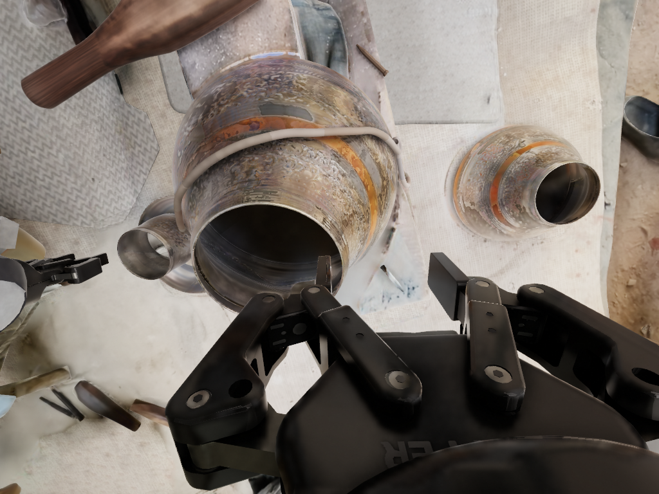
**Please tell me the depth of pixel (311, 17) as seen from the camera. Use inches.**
approx. 13.1 inches

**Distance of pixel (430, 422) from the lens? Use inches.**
approx. 2.6 inches

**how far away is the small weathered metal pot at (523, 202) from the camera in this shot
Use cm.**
approx. 52.2 centimeters

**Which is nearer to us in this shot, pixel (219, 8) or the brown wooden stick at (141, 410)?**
pixel (219, 8)

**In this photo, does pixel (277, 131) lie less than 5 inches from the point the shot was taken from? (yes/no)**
no

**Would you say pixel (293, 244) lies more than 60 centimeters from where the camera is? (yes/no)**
no

